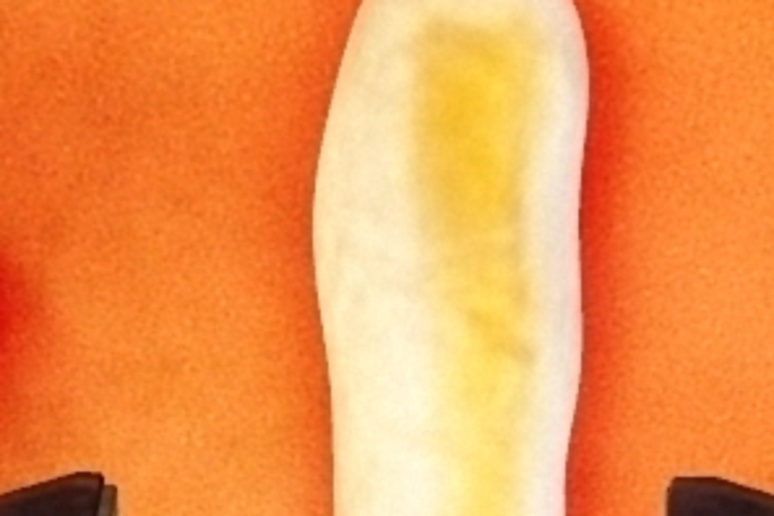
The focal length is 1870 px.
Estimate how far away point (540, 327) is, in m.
0.23
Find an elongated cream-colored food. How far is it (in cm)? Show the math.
Pixel: (418, 188)
Opposite edges: (320, 308), (580, 316)
Apparent span = sqrt((580 - 320)^2 + (316 - 308)^2) = 260 px
Real span: about 3.3 cm
Depth = focal length * real span / apparent span = 1870 * 3.3 / 260 = 23.7 cm
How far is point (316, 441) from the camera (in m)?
0.26
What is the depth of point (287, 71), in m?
0.24
